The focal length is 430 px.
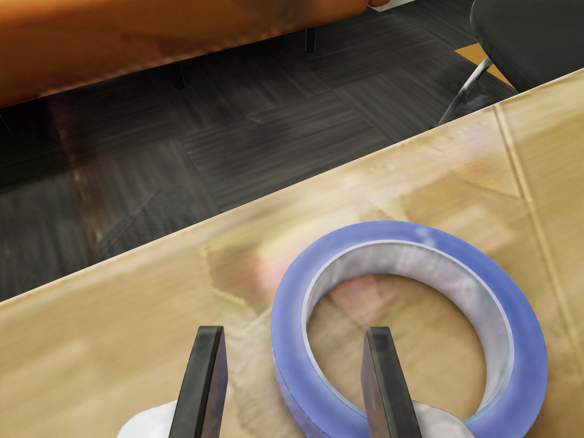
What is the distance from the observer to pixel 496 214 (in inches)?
9.24

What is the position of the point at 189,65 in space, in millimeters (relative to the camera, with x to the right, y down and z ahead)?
(-420, -627, 1753)

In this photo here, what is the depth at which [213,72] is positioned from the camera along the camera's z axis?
171.6cm

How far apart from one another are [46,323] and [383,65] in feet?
5.772

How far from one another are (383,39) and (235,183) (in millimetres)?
1075

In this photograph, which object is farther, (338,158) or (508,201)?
(338,158)

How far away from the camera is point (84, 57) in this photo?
1.273m

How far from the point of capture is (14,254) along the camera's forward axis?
113.1 centimetres

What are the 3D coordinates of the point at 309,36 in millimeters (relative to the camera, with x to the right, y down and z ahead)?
(70, -749, 1764)

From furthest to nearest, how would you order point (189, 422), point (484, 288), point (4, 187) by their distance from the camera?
point (4, 187)
point (484, 288)
point (189, 422)

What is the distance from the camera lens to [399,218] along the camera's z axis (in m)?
0.233

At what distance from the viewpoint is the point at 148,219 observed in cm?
121.0

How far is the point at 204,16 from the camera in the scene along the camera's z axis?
1363mm

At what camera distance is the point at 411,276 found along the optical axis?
8.12 inches

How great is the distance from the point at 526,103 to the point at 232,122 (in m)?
1.283

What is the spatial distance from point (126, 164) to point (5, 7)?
50.0cm

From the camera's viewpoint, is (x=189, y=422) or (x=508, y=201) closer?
(x=189, y=422)
